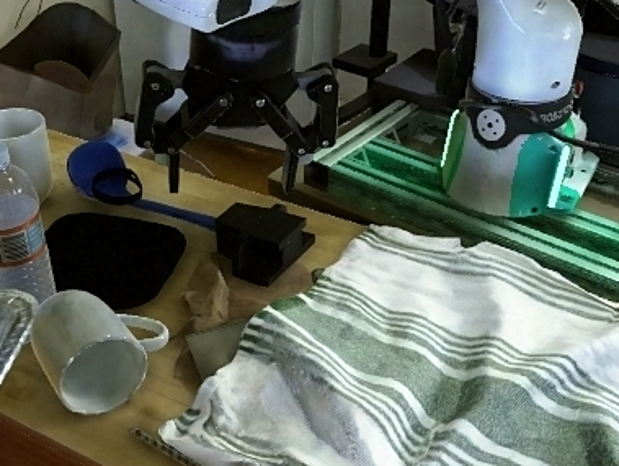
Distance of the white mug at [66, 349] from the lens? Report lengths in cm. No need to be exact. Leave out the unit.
69
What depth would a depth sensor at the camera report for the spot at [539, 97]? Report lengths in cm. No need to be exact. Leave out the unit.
98
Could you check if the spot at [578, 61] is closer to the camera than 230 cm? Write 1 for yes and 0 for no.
1
